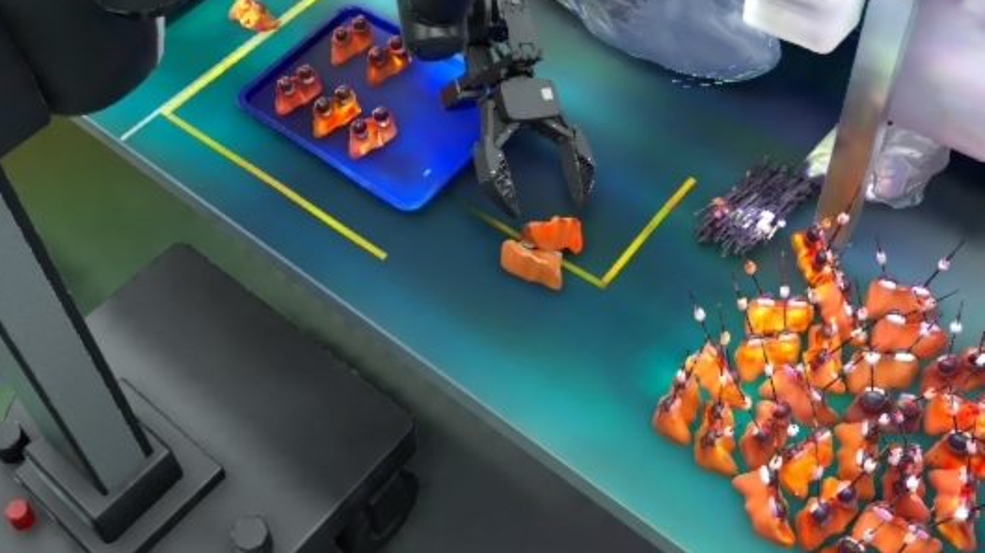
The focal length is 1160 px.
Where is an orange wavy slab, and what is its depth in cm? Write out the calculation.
Position in the image: (557, 233)
Edges: (519, 231), (580, 235)
Apparent span = sqrt((580 - 519)**2 + (235 - 231)**2) = 61 px
Actual span ~ 7.3 cm
Distance = focal length * actual span / apparent span = 1160 * 7.3 / 61 = 138.8 cm
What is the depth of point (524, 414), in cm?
123.2
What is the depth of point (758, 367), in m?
1.229
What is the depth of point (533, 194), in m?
1.428
